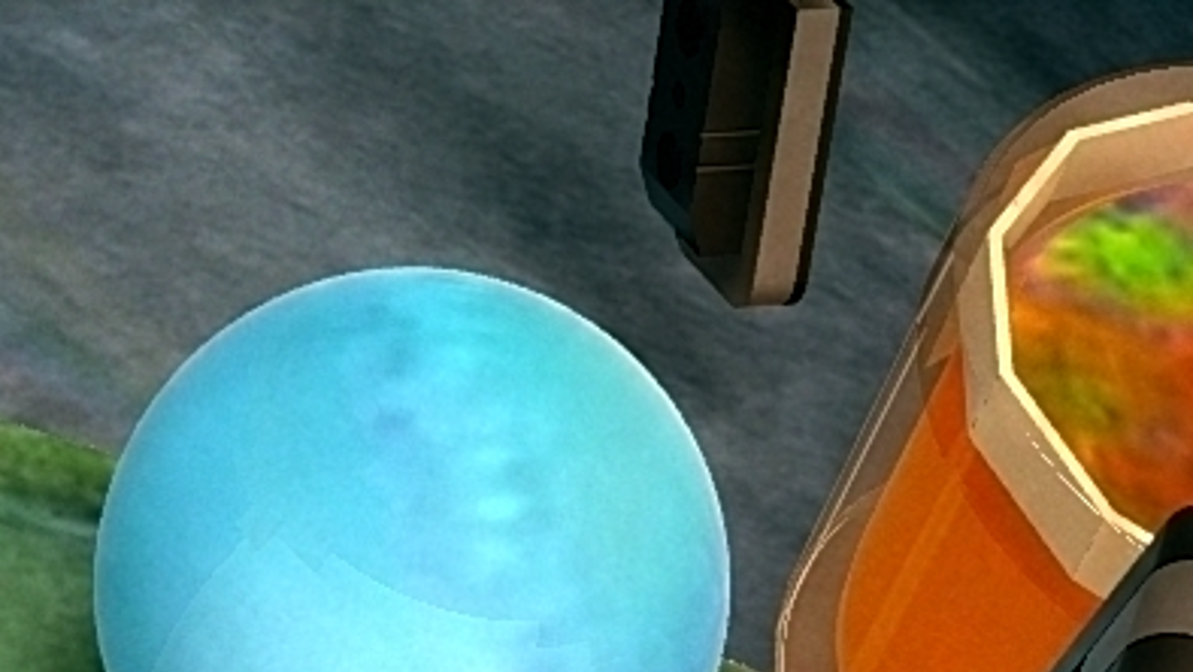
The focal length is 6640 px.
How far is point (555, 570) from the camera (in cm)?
61.3
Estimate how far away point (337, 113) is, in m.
0.768
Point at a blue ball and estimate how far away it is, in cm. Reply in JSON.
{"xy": [434, 670], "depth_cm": 61.2}
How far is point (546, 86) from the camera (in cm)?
77.9
